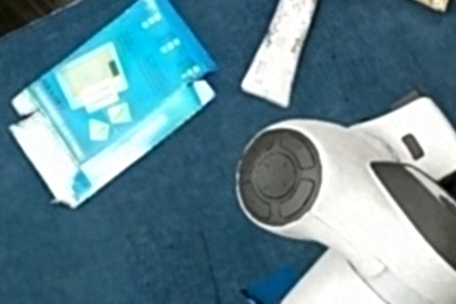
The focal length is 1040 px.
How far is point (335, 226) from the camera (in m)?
0.700
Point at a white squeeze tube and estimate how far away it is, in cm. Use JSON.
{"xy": [266, 68], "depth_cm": 118.4}
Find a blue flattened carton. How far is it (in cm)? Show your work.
Position in the image: (77, 143)
Endpoints: (31, 161), (195, 38)
Size in the image = √((195 - 31)² + (161 - 38)²) = 205 px
Physical size ≈ 23.9 cm
Distance = focal length × physical size / size in the image = 1040 × 23.9 / 205 = 121.2 cm
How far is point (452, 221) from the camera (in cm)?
69.8
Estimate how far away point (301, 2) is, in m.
1.191
